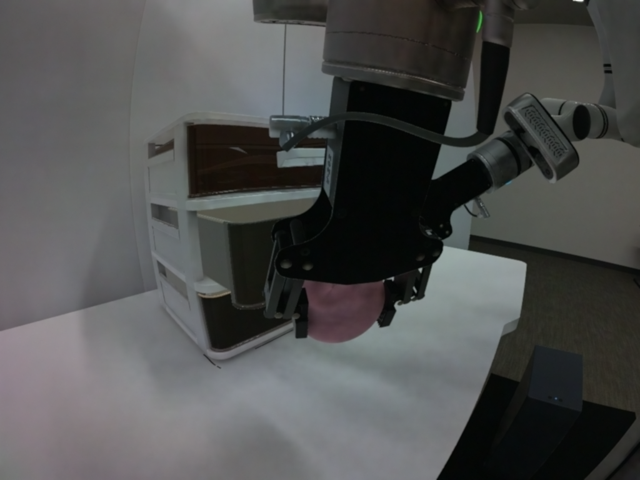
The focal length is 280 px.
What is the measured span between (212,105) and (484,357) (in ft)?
2.29

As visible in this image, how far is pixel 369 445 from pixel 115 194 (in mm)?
569

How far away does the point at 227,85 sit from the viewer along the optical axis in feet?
1.86

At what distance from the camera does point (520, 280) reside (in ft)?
1.82

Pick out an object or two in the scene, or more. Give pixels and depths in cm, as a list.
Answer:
- computer tower (561, 389): 53.3 cm

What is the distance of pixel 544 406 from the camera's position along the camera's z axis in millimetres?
513

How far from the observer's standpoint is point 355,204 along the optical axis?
4.49 inches

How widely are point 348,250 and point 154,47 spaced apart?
615mm

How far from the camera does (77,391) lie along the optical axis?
0.694ft

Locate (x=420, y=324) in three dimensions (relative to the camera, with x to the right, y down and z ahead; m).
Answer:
(0.160, 0.134, 0.411)

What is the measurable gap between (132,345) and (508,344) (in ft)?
6.17

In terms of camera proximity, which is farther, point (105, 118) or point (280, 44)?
point (280, 44)

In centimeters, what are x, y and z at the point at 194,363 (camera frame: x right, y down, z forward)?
(-16.1, 15.8, 31.0)

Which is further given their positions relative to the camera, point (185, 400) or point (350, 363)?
point (350, 363)

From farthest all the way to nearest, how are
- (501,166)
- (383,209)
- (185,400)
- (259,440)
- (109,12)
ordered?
(109,12), (501,166), (185,400), (259,440), (383,209)

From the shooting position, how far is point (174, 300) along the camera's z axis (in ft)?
1.25

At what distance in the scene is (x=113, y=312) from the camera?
0.41 meters

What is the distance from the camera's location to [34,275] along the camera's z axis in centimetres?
32.0
